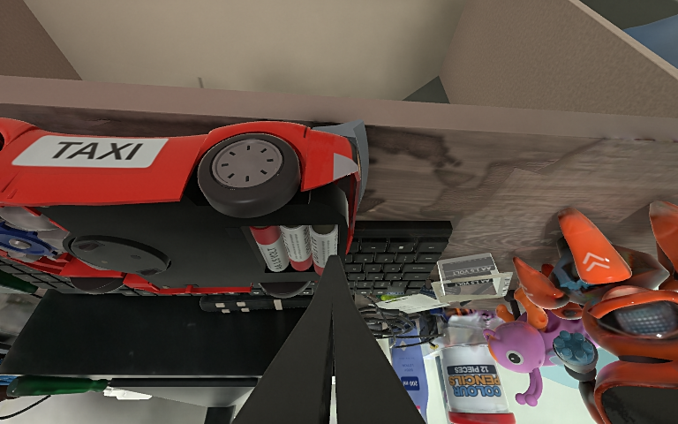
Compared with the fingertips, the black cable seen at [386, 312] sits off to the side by 0.075m right.
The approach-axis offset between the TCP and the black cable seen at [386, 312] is 0.114m.
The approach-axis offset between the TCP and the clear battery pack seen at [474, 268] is 0.079m.
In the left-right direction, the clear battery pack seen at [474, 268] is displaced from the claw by 0.139m right.
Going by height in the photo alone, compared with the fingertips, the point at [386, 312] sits lower.
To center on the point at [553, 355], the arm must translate right.
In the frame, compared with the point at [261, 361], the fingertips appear higher.
